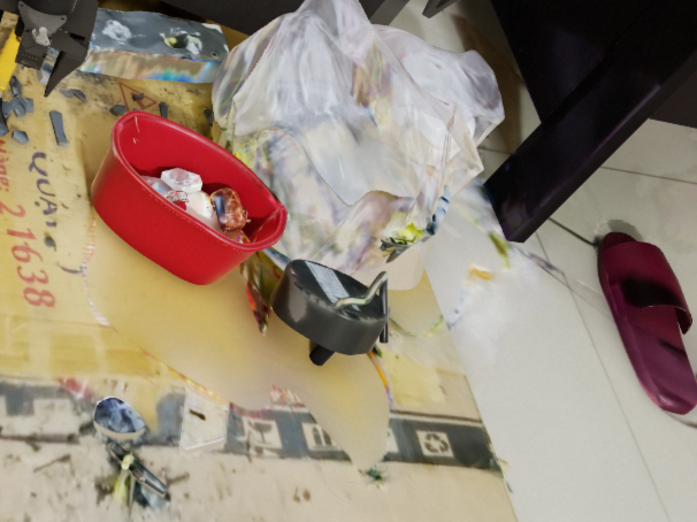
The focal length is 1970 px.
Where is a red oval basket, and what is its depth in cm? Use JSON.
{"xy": [160, 238], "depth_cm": 199.2}
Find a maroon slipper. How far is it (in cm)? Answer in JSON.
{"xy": [640, 289], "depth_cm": 238.4}
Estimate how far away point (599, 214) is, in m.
2.531
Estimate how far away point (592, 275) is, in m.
2.434
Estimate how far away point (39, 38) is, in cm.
179.8
